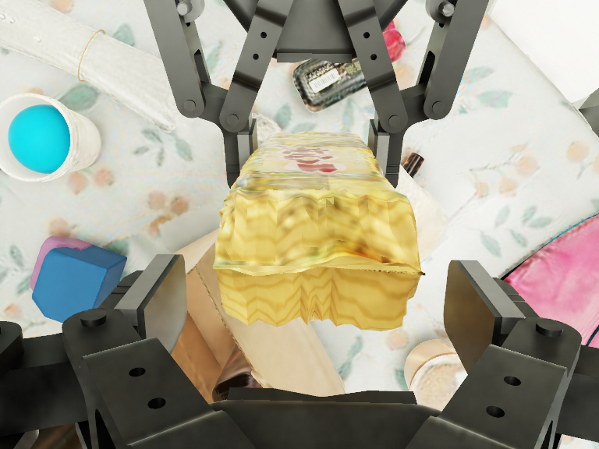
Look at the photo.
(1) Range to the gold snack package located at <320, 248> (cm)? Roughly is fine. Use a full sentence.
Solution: The gold snack package located at <320, 248> has a depth from the camera of 14 centimetres.
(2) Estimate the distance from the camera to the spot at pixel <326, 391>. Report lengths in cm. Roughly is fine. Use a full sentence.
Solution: In this image, the depth of the spot at pixel <326, 391> is roughly 42 centimetres.
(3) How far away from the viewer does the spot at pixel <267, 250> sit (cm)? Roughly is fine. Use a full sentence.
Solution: From the look of it, the spot at pixel <267, 250> is 15 centimetres from the camera.
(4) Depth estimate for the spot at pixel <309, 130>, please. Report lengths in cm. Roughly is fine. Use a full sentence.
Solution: The camera sees the spot at pixel <309, 130> at a depth of 51 centimetres.
